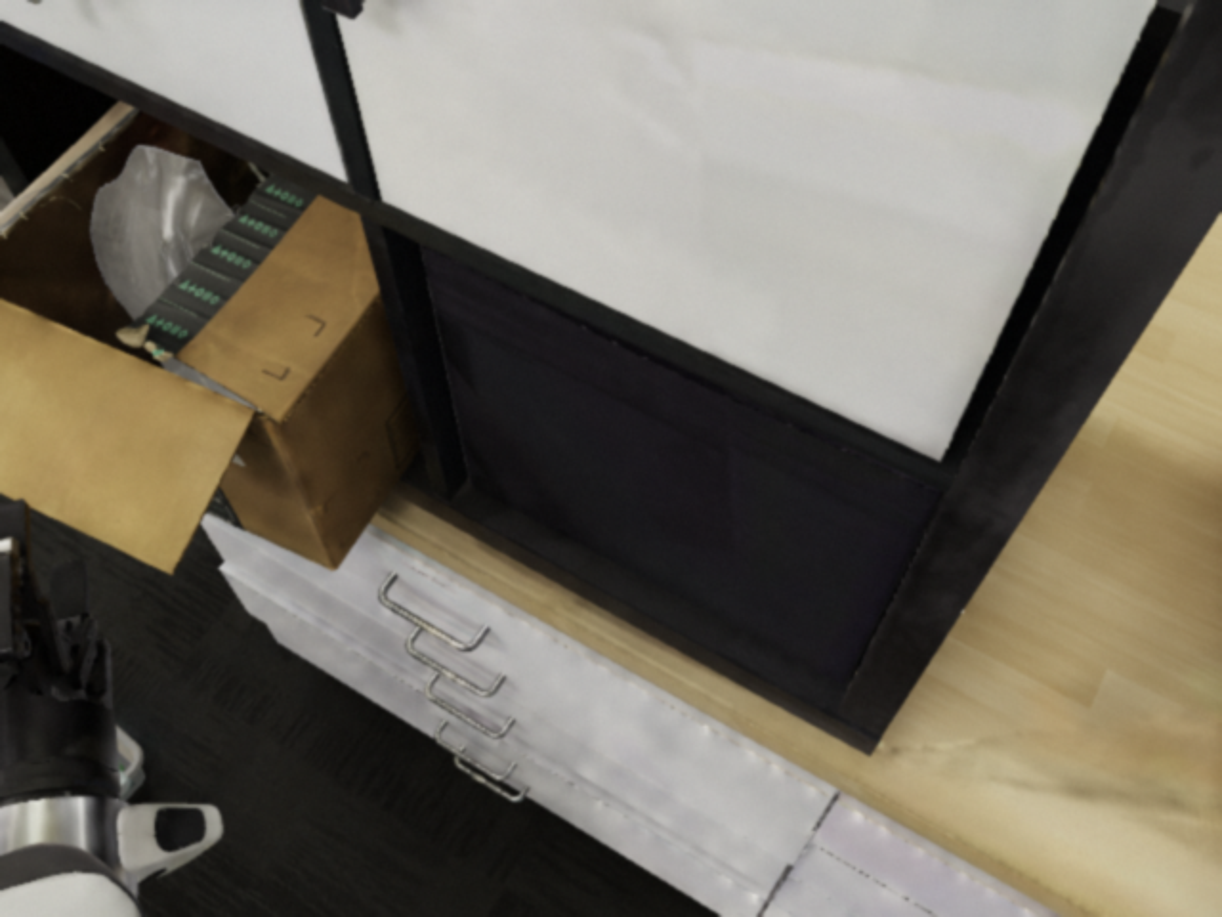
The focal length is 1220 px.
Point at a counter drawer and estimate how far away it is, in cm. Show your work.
Pixel: (590, 799)
Edges: (237, 595), (759, 911)
Apparent size = sqrt((759 - 237)**2 + (911 - 595)**2) = 610 px
Actual size ~ 75.2 cm
Depth = focal length * actual size / apparent size = 1220 * 75.2 / 610 = 150.4 cm
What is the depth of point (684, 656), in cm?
95.0
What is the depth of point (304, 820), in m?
1.719
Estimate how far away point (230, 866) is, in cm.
168.8
